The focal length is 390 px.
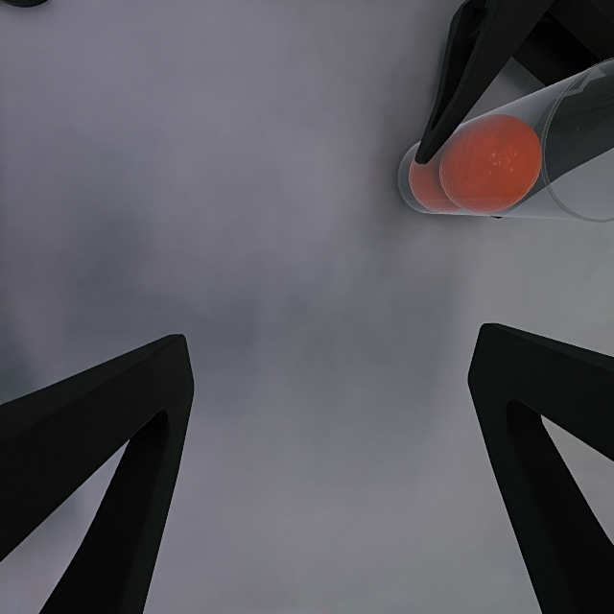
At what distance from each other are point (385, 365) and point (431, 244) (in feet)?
0.292

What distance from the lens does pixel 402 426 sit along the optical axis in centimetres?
29.0

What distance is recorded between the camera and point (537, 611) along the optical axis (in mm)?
353

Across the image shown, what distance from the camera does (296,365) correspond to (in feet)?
0.882

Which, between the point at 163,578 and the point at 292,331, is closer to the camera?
the point at 292,331

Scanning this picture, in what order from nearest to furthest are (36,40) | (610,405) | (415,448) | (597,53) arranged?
(610,405) < (597,53) < (36,40) < (415,448)

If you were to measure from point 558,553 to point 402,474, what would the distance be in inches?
10.61

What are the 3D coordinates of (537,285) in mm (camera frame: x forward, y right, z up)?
(271, 161, 15)

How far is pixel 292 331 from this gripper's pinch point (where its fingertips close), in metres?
0.186

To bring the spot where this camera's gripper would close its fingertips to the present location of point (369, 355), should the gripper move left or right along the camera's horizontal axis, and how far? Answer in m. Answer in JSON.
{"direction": "right", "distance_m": 0.040}

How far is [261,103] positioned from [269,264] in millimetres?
94

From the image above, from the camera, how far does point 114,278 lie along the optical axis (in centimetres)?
24.2

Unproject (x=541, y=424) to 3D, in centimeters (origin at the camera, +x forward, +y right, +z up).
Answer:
(6.3, 3.8, -1.9)

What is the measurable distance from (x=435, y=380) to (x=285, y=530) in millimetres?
165

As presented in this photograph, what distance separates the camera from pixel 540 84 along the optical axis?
23.8 centimetres

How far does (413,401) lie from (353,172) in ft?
0.547

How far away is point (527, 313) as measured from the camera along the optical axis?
0.906 feet

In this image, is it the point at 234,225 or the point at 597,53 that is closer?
the point at 597,53

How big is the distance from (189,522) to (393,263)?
0.244m

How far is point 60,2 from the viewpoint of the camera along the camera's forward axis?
204mm

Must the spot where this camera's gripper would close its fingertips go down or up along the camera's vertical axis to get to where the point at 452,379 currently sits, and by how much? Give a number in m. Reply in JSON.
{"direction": "down", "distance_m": 0.043}

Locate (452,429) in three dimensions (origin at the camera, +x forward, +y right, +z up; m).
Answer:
(0.295, 0.110, -0.093)

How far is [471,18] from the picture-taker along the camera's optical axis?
0.614 feet

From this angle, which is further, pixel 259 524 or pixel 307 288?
pixel 259 524

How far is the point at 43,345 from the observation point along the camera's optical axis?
0.816 feet

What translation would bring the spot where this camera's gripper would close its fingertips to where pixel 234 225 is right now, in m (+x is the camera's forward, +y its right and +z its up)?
(0.164, -0.050, 0.060)

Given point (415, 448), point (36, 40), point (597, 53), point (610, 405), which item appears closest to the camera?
point (610, 405)
